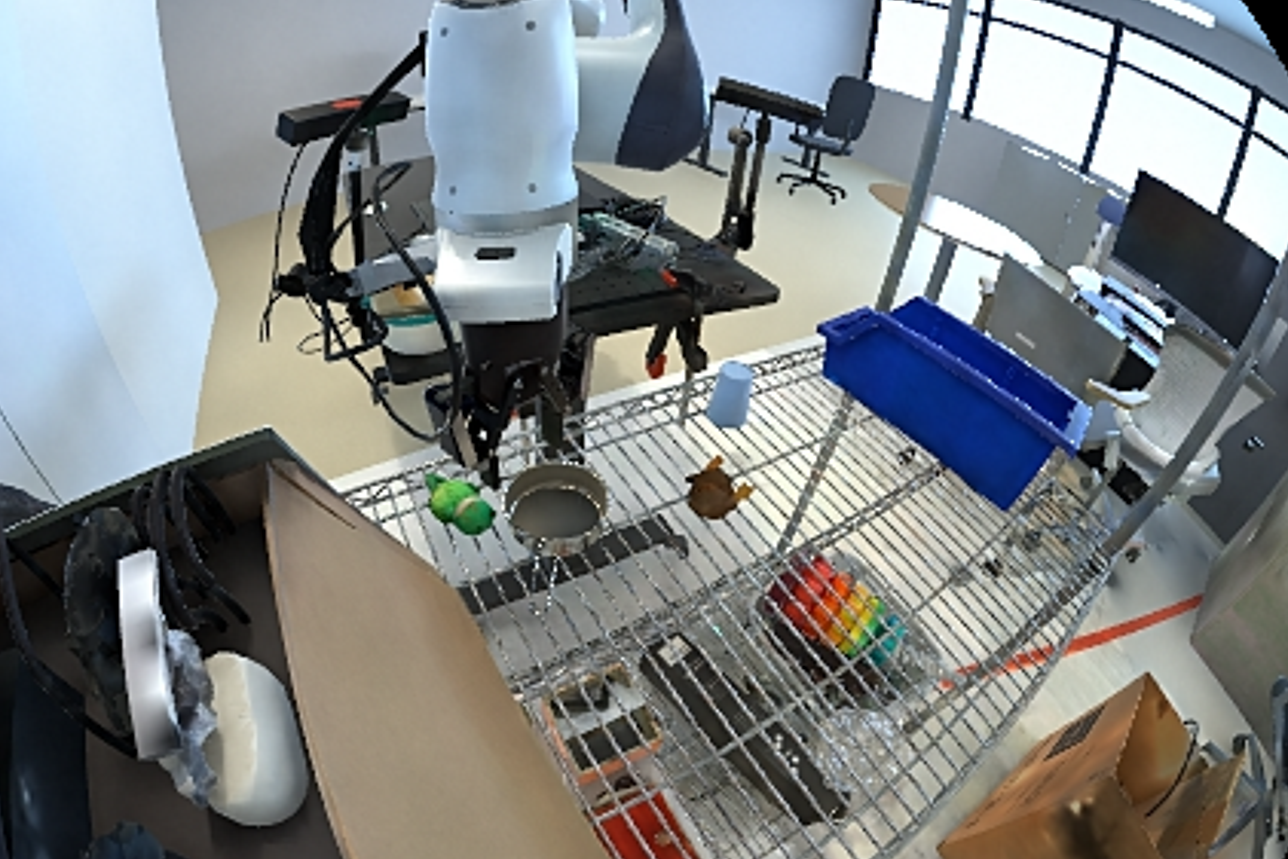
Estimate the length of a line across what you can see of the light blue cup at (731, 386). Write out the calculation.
Physical span ≈ 7.6 cm
Opposite edges: (725, 427), (735, 361)
Apparent span = sqrt((735 - 725)^2 + (427 - 361)^2) = 67 px
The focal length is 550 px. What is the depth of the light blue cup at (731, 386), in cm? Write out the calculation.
Distance = focal length * physical span / apparent span = 550 * 7.6 / 67 = 62.4 cm
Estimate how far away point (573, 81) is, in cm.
24.5
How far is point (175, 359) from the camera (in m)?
1.55
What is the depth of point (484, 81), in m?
0.22
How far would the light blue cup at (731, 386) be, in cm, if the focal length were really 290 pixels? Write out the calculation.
Distance = focal length * physical span / apparent span = 290 * 7.6 / 67 = 32.9 cm
